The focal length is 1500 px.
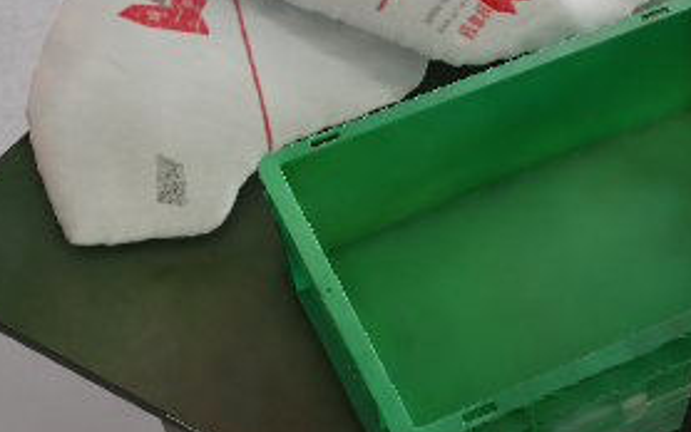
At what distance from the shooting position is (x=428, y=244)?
1.210 meters

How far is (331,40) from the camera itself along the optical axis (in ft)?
4.420

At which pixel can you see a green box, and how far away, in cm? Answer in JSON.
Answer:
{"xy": [456, 227], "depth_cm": 121.8}

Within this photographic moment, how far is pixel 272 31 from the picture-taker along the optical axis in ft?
4.457

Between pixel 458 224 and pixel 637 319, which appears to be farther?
pixel 458 224

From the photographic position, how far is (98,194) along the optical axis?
1.275m

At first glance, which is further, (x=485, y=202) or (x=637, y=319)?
(x=485, y=202)

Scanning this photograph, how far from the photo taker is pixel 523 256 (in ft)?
3.897

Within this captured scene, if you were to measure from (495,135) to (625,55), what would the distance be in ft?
0.402

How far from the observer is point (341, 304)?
3.405 feet

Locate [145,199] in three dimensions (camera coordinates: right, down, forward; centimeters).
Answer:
(-16.5, -1.4, 126.1)

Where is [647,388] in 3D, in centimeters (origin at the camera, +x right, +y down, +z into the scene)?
(20.9, 12.0, 103.5)

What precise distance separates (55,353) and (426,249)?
0.301 meters

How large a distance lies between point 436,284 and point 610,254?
13.9 cm

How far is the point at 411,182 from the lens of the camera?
1.203m

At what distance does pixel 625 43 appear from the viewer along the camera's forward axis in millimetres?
1186

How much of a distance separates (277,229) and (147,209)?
0.108 m
